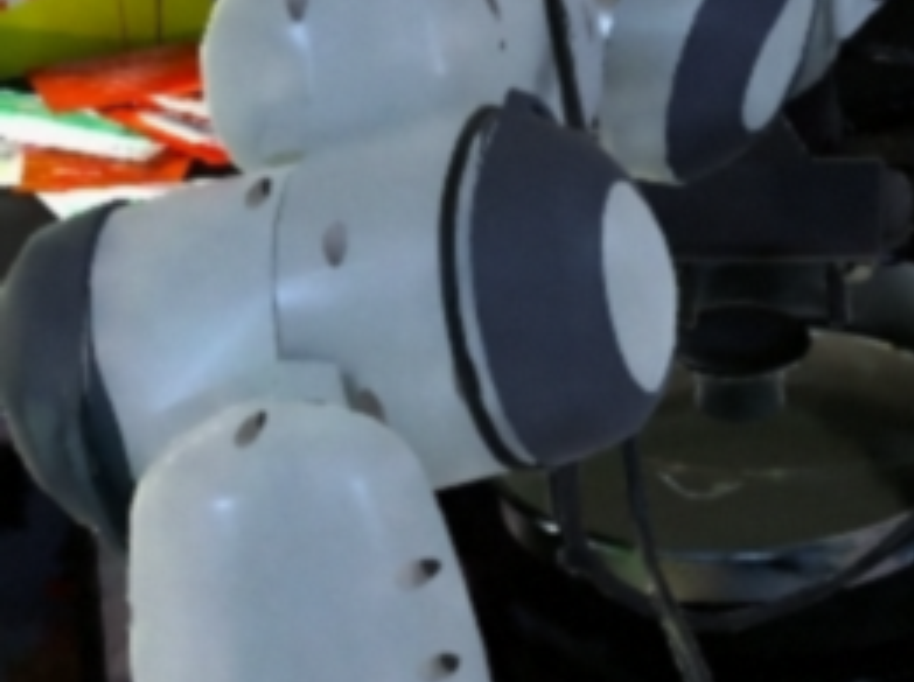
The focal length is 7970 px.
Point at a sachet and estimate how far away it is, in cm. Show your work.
Position in the image: (162, 166)
Endpoints: (21, 166), (188, 166)
Span in pixels = 188 - 21 = 167 px
Actual span: about 6.7 cm
Depth = focal length * actual span / span in pixels = 7970 * 6.7 / 167 = 319.8 cm
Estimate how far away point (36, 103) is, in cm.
323.1
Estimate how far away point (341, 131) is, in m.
2.535
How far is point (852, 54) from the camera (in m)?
3.036
